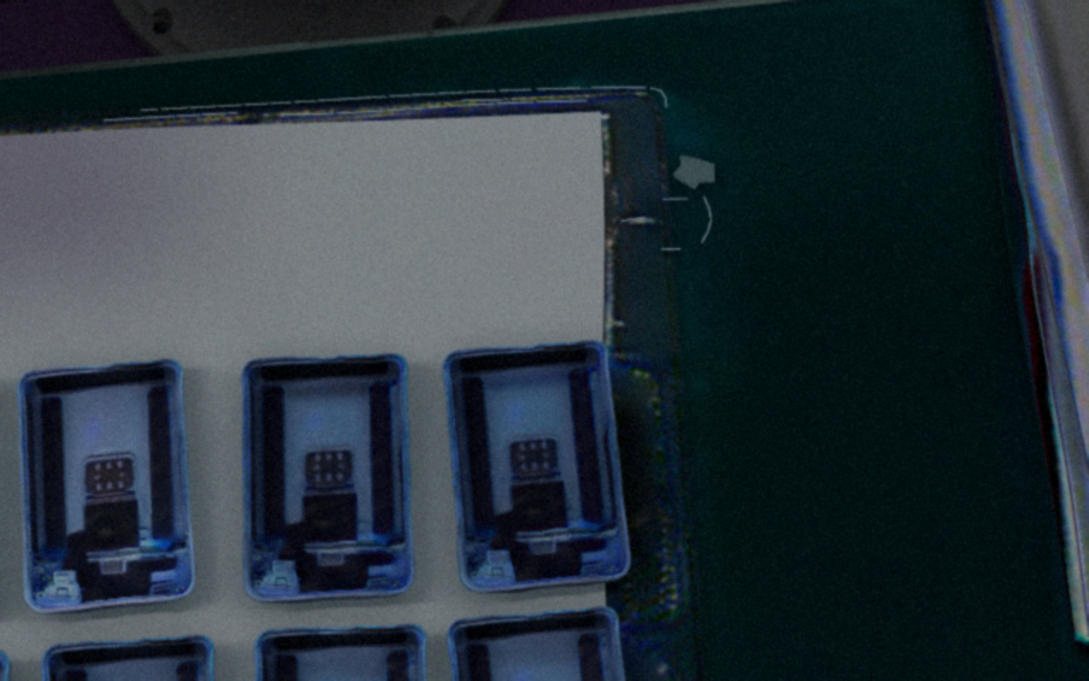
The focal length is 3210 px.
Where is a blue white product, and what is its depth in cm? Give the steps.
Location: (125, 478)
Endpoints: (21, 492), (189, 481)
Size in the image = √((189 - 21)² + (492 - 481)²) = 168 px
Real size ≈ 6.4 cm
Distance from the camera = focal length · real size / size in the image = 3210 · 6.4 / 168 = 122.3 cm
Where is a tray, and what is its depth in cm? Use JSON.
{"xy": [655, 583], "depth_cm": 122.0}
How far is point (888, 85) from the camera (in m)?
1.32
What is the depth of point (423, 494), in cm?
123.5
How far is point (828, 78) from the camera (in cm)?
131.9
